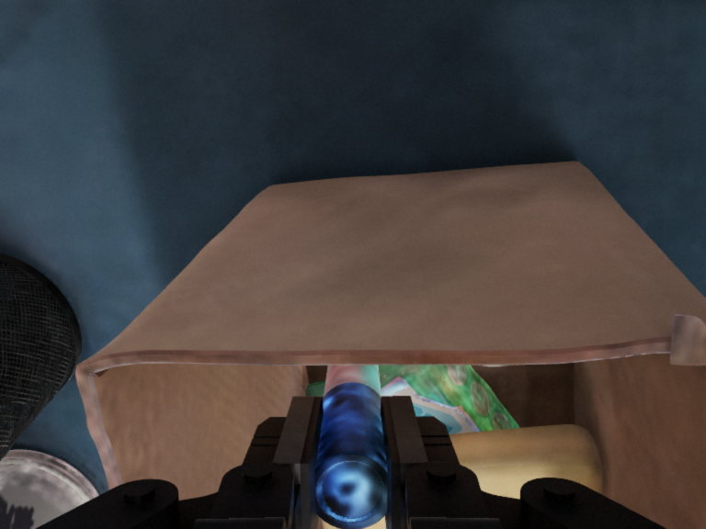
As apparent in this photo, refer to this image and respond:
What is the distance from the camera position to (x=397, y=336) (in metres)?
0.136

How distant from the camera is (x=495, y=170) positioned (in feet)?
0.853

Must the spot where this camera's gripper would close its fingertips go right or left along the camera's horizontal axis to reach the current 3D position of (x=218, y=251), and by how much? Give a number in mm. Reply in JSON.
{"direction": "left", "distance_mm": 40}

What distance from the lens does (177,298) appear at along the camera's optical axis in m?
0.166

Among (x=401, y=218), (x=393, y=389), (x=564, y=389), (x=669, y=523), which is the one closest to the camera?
(x=669, y=523)

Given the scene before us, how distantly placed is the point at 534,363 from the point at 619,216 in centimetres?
9.1

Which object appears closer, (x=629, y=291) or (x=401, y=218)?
(x=629, y=291)

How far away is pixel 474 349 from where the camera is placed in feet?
0.422

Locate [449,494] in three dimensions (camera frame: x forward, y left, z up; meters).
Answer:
(0.106, -0.015, -0.037)

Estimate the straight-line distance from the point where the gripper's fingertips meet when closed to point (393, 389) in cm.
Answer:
12.8

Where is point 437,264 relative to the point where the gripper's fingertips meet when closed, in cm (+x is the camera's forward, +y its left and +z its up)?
(2.4, -2.2, 4.2)

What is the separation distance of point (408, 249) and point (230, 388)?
3.03 inches

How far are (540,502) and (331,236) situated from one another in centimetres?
11.7

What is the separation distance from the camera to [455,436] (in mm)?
274

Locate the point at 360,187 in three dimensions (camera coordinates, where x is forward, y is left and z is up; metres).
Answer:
(0.255, -0.003, 0.029)

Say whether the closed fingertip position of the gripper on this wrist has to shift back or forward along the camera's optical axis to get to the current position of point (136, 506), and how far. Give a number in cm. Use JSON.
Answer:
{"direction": "back", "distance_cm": 4.7}

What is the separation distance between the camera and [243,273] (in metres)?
0.179

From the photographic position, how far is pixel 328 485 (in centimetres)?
13.4

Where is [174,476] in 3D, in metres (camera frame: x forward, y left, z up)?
(0.175, 0.047, -0.056)

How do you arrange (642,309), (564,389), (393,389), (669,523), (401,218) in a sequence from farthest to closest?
(564,389) → (393,389) → (401,218) → (669,523) → (642,309)

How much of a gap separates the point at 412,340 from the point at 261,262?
0.067 m

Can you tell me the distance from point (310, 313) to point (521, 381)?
0.179 m

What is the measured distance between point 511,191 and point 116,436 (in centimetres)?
14.9

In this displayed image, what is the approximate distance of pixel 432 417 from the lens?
0.150 m

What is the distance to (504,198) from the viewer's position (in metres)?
0.224

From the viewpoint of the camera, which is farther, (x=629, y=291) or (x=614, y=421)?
(x=614, y=421)

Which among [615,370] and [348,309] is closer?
[348,309]
